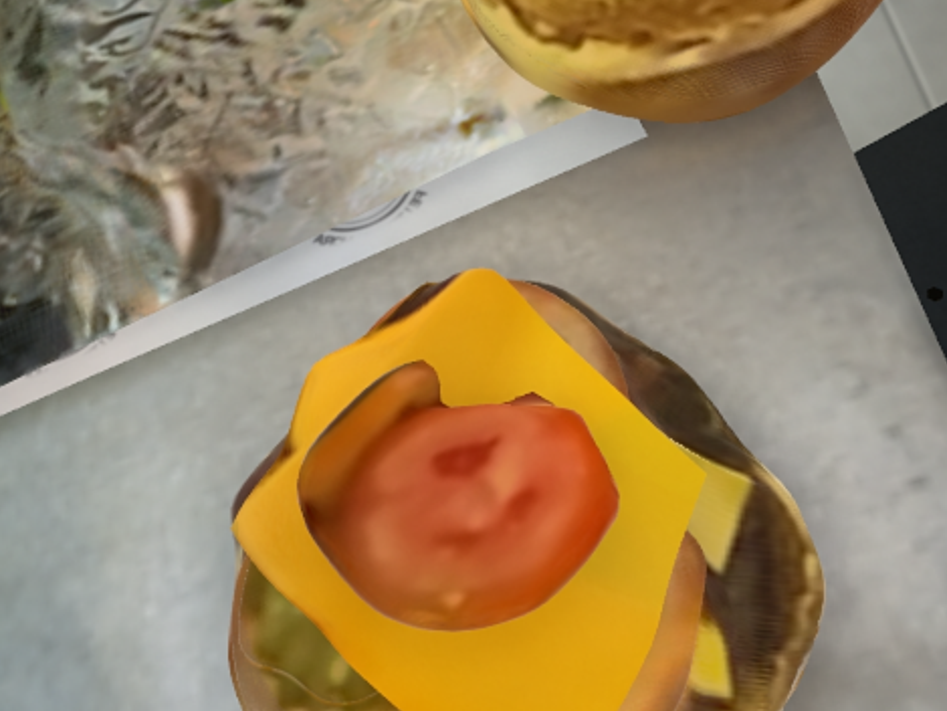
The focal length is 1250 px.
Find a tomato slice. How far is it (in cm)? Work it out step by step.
Pixel: (453, 556)
Opposite edges: (357, 593), (549, 402)
Apparent span = sqrt((549 - 357)**2 + (593 - 402)**2) = 271 px
Physical span ~ 5.0 cm
Distance from the camera = focal length * physical span / apparent span = 1250 * 5.0 / 271 = 23.1 cm
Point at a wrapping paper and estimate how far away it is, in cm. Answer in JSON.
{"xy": [560, 144], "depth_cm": 33.0}
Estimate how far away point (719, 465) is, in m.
0.264
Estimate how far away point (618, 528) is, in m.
0.233
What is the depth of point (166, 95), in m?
0.365
